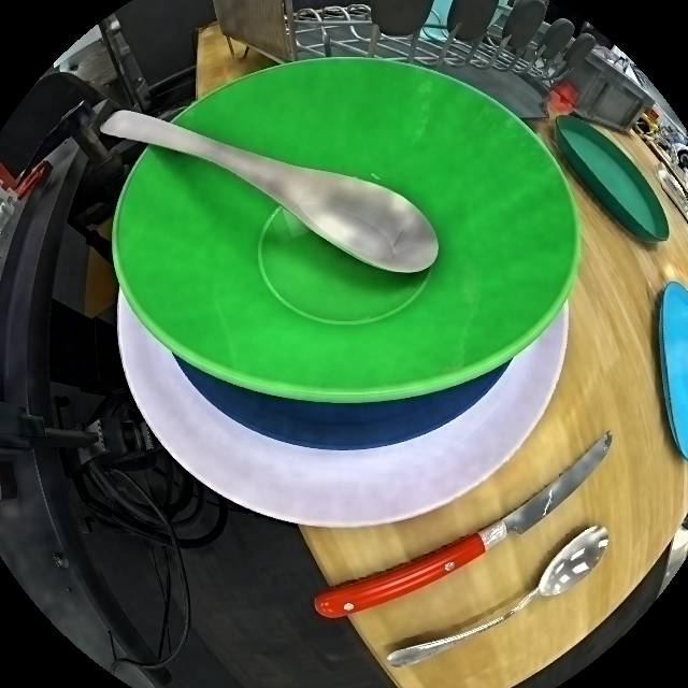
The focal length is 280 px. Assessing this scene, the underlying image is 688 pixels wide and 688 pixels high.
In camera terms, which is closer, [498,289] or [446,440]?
[498,289]

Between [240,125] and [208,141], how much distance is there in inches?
1.24

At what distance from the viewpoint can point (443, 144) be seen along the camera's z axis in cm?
10.7

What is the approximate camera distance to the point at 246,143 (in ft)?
0.351

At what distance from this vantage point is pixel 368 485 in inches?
4.21

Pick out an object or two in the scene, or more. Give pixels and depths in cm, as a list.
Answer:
- butter knife (373, 593): 8.9 cm
- dark green plate (575, 140): 18.5 cm

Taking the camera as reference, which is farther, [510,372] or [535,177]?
[510,372]

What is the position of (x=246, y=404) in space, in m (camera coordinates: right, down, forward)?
(-0.040, 0.025, 0.109)

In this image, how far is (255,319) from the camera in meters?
0.095

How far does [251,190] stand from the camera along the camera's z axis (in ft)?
0.400

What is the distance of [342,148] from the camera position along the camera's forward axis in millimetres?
128

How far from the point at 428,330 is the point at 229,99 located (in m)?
0.136

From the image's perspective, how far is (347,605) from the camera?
87mm

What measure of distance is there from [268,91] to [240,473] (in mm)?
179

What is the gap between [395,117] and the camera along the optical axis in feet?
0.359

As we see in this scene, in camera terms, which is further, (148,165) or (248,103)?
(248,103)

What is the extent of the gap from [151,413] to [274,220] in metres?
0.113

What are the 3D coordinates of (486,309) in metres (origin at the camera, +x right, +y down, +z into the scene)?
(0.043, -0.011, 0.076)
